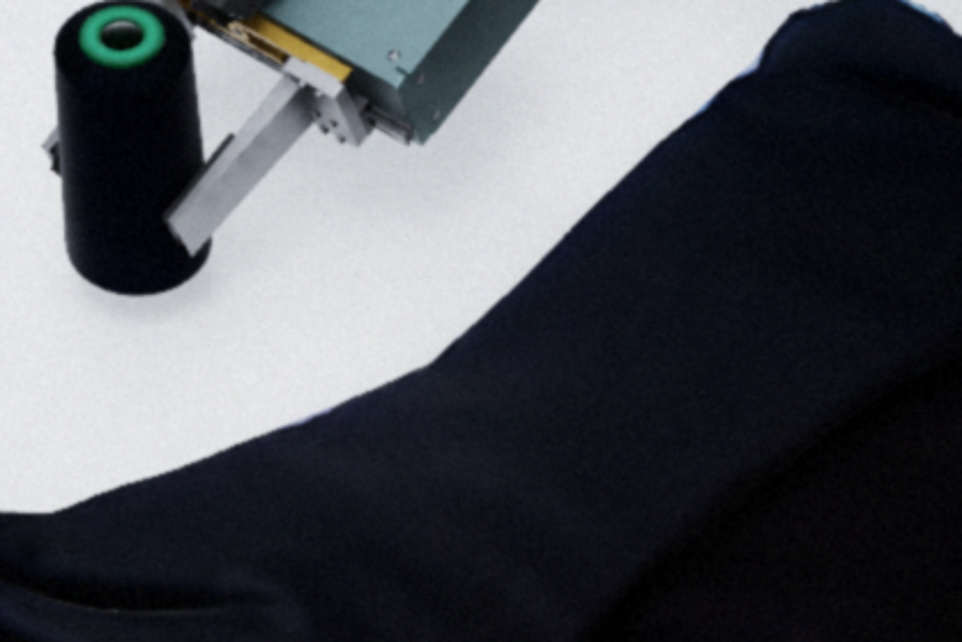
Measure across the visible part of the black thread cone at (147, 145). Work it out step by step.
Physical size ≈ 5.1 cm
Edge pixels: (59, 152), (202, 142)
Size in the image = √((202 - 59)² + (152 - 142)²) = 143 px
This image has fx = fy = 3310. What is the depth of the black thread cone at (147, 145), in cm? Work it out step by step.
Distance = focal length × physical size / size in the image = 3310 × 5.1 / 143 = 118.0 cm
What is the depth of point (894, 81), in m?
1.247
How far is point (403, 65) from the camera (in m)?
1.187
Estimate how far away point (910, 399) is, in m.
1.169
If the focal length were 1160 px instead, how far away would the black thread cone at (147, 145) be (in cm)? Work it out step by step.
Distance = focal length × physical size / size in the image = 1160 × 5.1 / 143 = 41.4 cm
